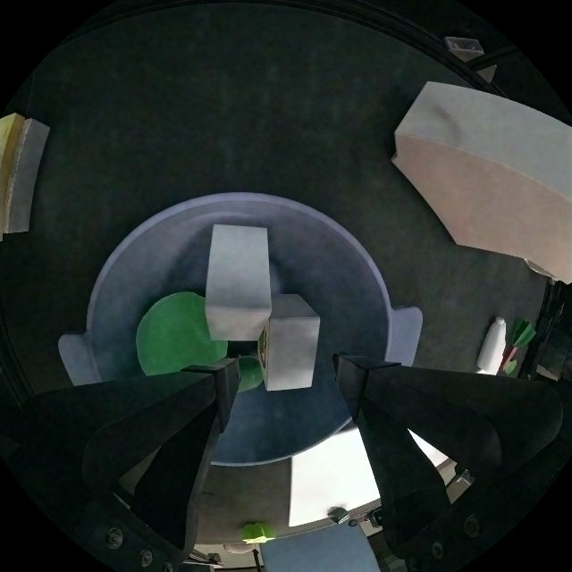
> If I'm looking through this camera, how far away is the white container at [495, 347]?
Roughly 0.185 metres
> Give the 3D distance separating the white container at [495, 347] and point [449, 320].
Roughly 0.107 metres
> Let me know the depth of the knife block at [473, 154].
Roughly 0.069 metres
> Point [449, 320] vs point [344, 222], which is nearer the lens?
Point [344, 222]
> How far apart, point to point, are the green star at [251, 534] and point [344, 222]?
Roughly 0.402 metres
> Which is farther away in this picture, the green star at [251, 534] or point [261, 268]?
The green star at [251, 534]
